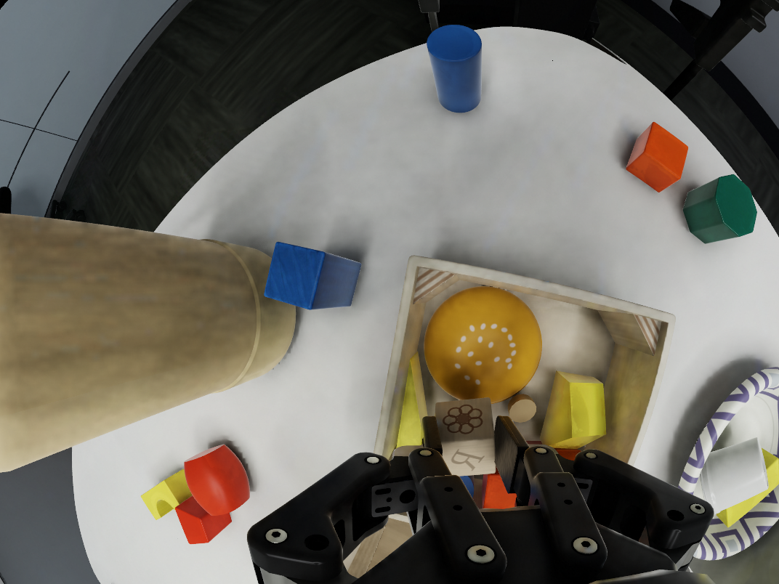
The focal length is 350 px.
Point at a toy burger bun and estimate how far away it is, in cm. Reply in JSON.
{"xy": [475, 324], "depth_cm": 19.1}
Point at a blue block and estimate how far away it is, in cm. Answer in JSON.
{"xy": [305, 275], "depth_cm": 16.4}
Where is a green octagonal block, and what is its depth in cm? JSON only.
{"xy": [719, 218], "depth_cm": 13.4}
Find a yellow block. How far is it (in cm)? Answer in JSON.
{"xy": [573, 427], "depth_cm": 16.2}
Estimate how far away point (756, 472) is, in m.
0.121
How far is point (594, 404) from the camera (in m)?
0.170
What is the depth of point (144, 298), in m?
0.107
